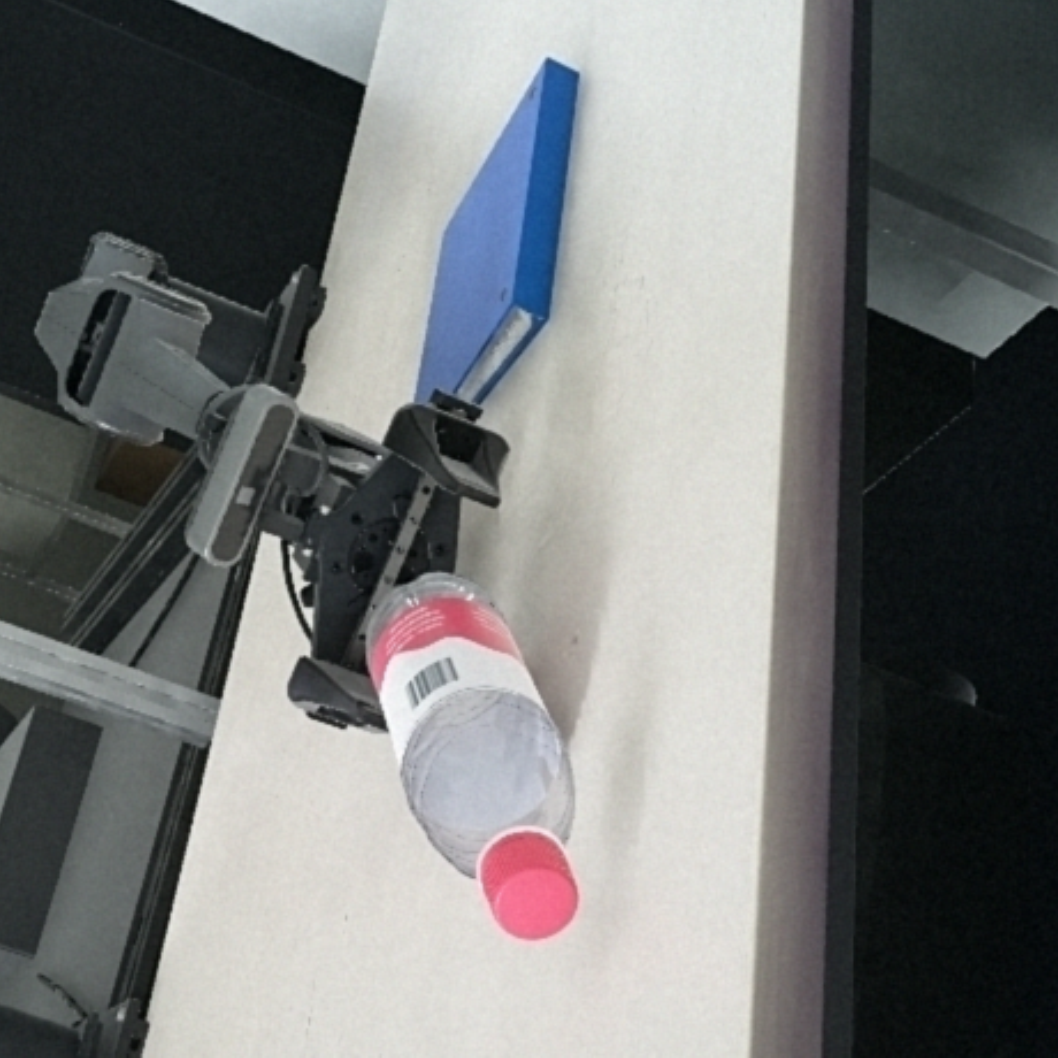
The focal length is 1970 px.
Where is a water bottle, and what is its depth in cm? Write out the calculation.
Position in the image: (481, 707)
Opposite edges: (406, 793), (553, 723)
Span in pixels = sqrt((553 - 406)^2 + (793 - 723)^2) = 163 px
Real span: about 6.1 cm
Depth = focal length * real span / span in pixels = 1970 * 6.1 / 163 = 73.7 cm
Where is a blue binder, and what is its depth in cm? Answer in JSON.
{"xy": [495, 244], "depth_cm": 104.9}
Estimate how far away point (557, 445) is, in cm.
89.7
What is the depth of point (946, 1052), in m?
1.54
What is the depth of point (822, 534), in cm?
66.5
